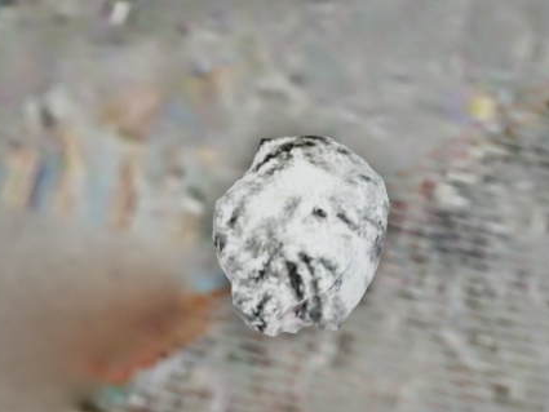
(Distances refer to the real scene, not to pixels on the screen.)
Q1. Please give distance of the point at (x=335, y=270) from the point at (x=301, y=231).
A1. approx. 0.4 inches

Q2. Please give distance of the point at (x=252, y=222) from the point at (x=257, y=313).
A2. approx. 0.7 inches

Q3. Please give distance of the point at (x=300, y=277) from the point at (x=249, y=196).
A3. approx. 0.8 inches

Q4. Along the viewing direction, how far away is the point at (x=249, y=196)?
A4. approx. 9.6 inches

